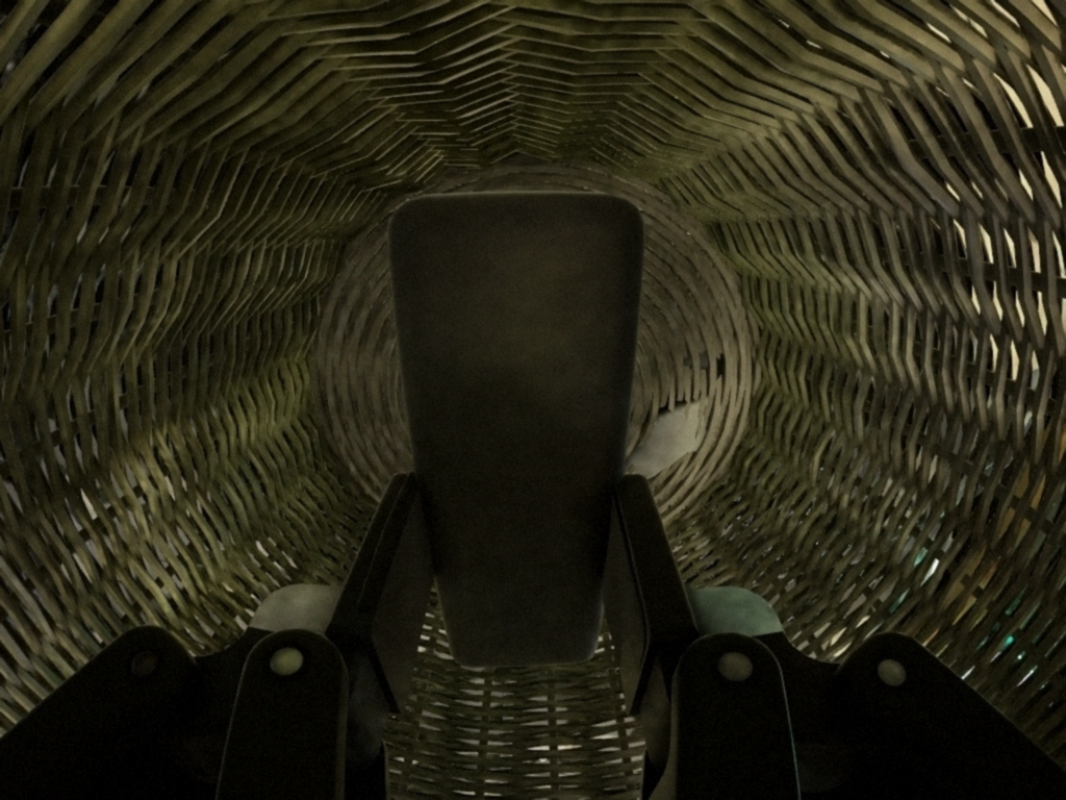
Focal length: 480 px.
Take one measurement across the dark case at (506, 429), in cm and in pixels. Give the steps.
Physical span ≈ 3.4 cm
Opposite edges: (408, 429), (628, 429)
Span in pixels = 628 - 408 = 220 px
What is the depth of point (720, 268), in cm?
15.8
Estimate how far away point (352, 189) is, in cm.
12.1
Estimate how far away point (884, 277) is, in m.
0.087
